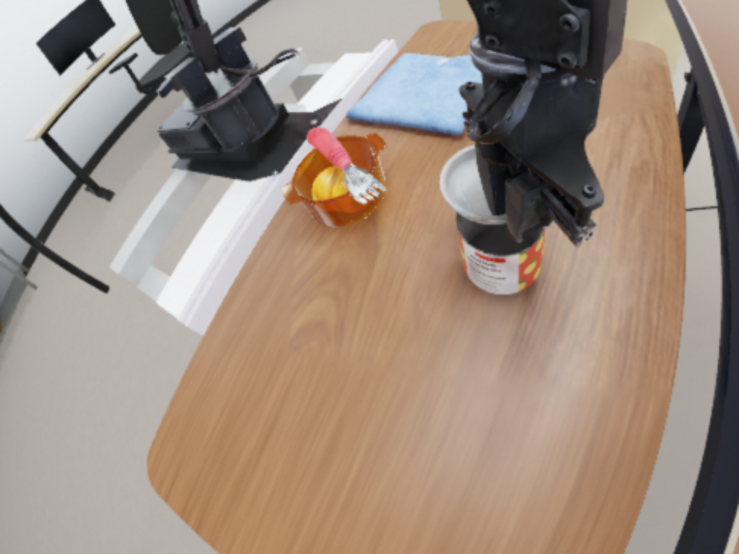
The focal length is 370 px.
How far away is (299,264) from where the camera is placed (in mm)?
336

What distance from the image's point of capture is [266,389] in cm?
28.7

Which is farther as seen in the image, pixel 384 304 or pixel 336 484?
pixel 384 304

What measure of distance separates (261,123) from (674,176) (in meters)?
0.452

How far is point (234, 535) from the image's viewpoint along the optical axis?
234mm

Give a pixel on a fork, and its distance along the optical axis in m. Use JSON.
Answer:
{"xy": [314, 135], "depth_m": 0.333}

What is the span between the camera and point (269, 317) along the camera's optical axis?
1.046 ft

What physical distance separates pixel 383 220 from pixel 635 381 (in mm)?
245

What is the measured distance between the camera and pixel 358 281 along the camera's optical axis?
30.7cm

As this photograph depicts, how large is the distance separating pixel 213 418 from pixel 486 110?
307 millimetres

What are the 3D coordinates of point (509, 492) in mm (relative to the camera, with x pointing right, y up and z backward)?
(84, -139, -197)

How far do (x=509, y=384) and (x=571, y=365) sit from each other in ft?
0.149

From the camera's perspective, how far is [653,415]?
0.600 ft

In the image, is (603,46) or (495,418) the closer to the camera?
(603,46)

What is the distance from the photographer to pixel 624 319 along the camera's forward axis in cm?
22.0

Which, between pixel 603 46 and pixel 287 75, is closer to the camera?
pixel 603 46

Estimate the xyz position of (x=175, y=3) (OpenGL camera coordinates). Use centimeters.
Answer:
(-20.4, 26.2, -26.3)

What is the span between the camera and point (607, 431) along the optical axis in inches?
7.53
